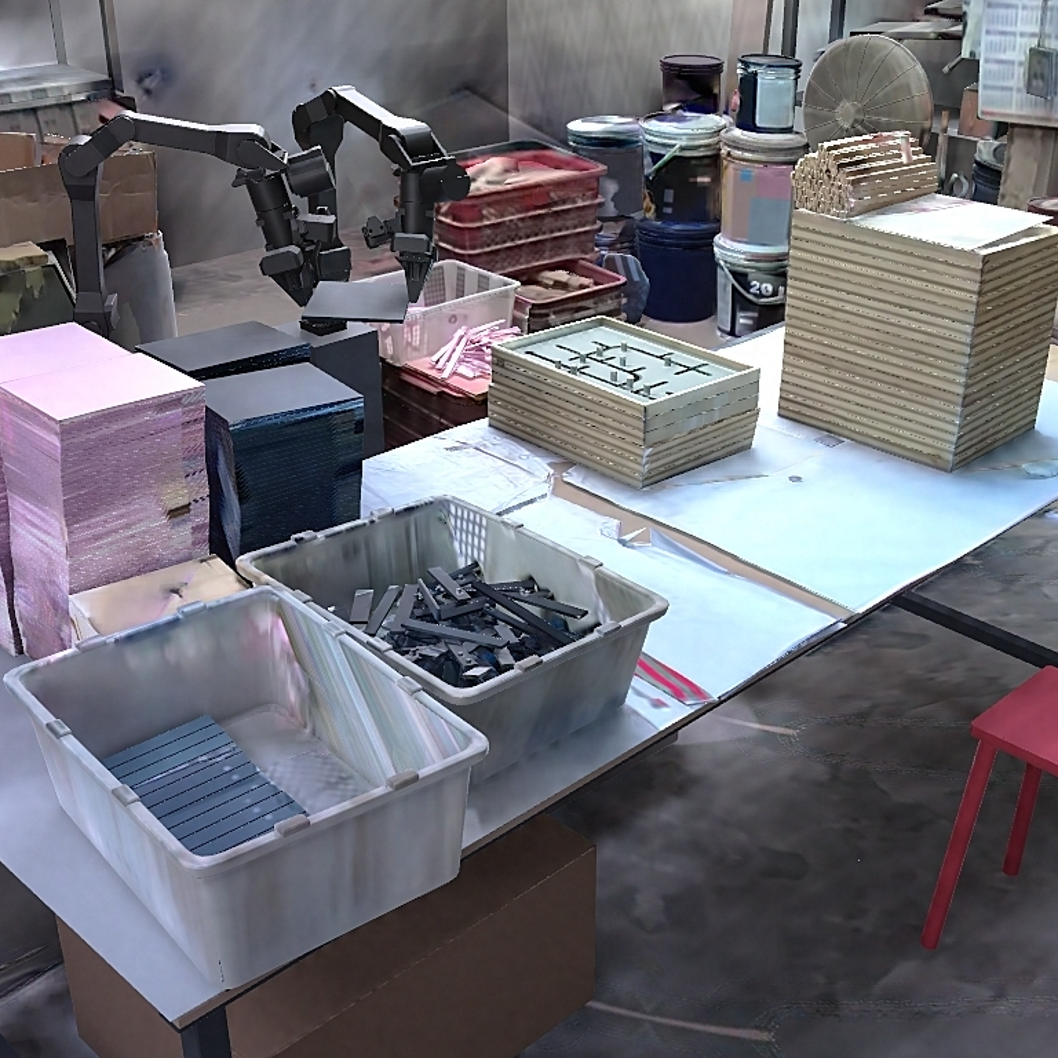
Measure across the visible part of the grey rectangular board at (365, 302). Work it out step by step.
True span ≈ 15.8 cm
Opposite edges: (308, 300), (408, 304)
Span in the image = √((408 - 308)² + (304 - 300)²) = 100 px
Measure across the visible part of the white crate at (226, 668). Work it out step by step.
True span ≈ 39.6 cm
Opposite edges: (93, 844), (417, 682)
Span in the image = √((417 - 93)² + (844 - 682)²) = 362 px
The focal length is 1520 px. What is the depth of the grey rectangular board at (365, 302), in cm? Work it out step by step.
Distance from the camera = focal length × true span / span in the image = 1520 × 15.8 / 100 = 240.2 cm
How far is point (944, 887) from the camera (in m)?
2.629
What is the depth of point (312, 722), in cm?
190.4
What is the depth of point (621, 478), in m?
2.647
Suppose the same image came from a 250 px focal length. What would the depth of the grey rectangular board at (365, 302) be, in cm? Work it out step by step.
Distance from the camera = focal length × true span / span in the image = 250 × 15.8 / 100 = 39.5 cm
